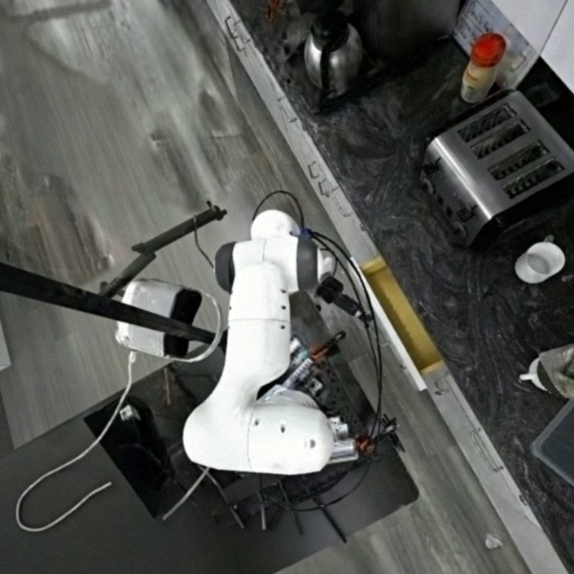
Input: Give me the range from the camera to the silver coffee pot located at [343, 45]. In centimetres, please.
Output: Roughly 112.5 cm.
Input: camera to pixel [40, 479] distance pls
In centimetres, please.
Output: Roughly 118.7 cm.
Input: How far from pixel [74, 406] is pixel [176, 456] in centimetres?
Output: Roughly 129.4 cm.
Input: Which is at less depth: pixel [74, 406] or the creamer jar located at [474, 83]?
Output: The creamer jar located at [474, 83].
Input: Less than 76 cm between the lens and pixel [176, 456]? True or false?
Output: False.
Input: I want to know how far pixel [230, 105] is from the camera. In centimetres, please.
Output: Roughly 237.7 cm.
